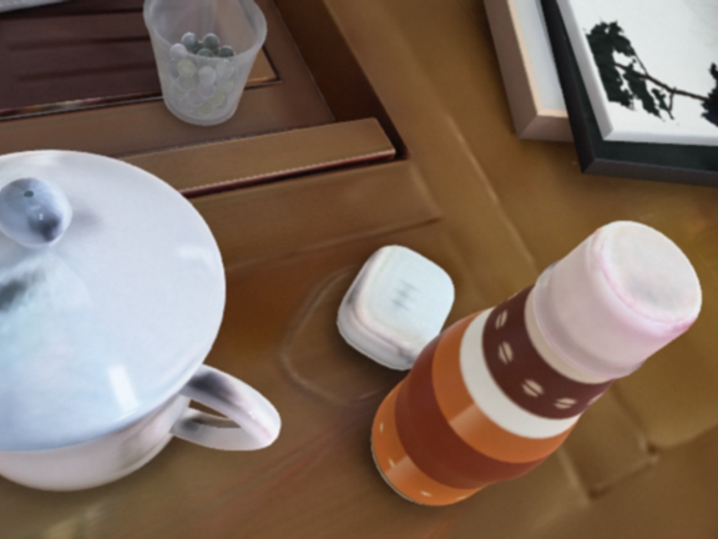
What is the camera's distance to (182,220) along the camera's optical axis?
0.677 feet

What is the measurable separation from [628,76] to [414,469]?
0.287 metres

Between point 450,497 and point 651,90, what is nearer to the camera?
point 450,497

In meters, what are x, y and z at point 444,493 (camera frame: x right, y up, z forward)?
(0.034, -0.089, 0.253)

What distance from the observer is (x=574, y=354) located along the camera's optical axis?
16.6cm

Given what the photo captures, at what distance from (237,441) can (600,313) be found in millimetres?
129

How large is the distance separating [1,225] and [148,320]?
0.044 meters

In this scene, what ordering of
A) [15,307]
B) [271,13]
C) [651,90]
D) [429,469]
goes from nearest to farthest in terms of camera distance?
[15,307] < [429,469] < [651,90] < [271,13]

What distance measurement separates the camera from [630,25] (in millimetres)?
416

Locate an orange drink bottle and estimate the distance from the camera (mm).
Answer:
(499, 383), 190 mm

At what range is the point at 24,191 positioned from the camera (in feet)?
0.510

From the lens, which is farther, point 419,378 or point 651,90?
point 651,90

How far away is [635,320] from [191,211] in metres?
0.140

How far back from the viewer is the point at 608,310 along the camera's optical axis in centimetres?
15.0

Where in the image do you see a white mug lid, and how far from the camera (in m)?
(51, 336), 0.168 m

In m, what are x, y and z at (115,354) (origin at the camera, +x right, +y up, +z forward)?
(-0.065, -0.023, 0.175)

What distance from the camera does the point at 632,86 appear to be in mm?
392

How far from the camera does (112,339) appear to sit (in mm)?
175

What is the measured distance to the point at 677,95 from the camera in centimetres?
40.1
